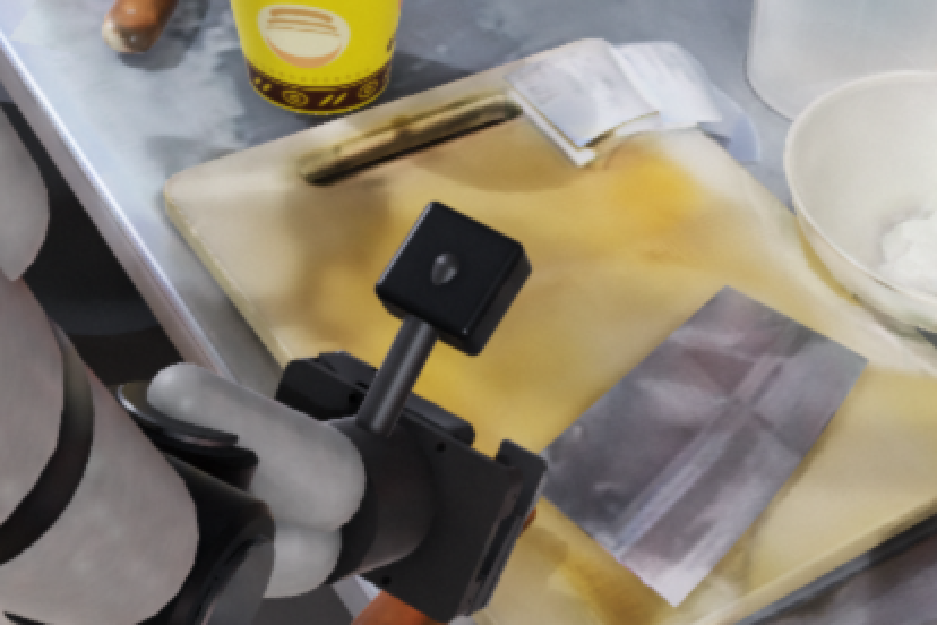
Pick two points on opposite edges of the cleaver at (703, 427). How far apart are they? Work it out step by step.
True size: about 9.7 cm
Edges: (633, 369), (778, 490)
Apparent size = sqrt((778 - 633)^2 + (490 - 369)^2) = 189 px
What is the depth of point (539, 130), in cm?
95.0
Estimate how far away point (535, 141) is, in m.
0.94
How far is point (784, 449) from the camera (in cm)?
80.1
